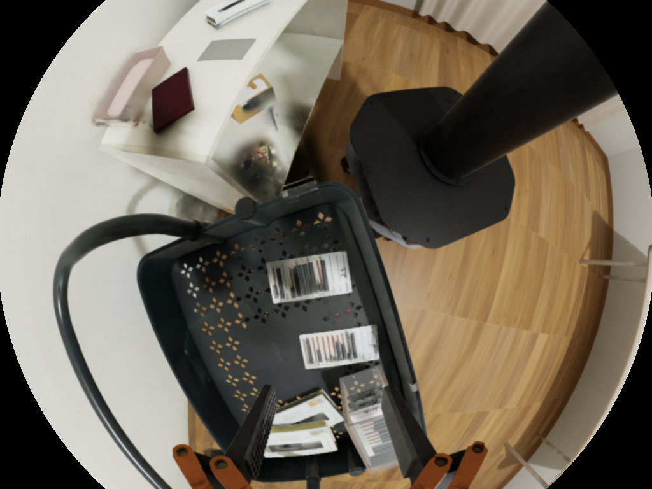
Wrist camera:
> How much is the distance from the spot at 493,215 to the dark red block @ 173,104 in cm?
about 78.7 cm
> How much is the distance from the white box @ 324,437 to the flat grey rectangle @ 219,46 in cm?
about 62.5 cm
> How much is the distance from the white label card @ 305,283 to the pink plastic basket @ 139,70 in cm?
about 46.7 cm
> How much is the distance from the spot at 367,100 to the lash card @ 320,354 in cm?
about 62.4 cm
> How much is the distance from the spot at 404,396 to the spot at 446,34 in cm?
about 199.6 cm
